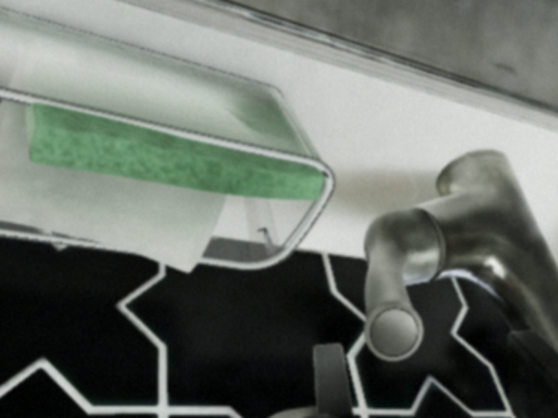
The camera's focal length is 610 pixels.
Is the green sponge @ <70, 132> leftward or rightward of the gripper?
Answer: That's left.
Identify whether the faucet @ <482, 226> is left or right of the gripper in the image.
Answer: right
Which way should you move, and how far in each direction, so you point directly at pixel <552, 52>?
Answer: 158 mm to the right and 102 mm up to line up with pixel <552, 52>.
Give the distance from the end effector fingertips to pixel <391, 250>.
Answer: Pixel <391, 250> is 105 mm away.
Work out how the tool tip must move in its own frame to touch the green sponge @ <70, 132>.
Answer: In the end effector's own frame, reaching the green sponge @ <70, 132> takes a move of 104 mm to the left, 60 mm up and 41 mm forward.
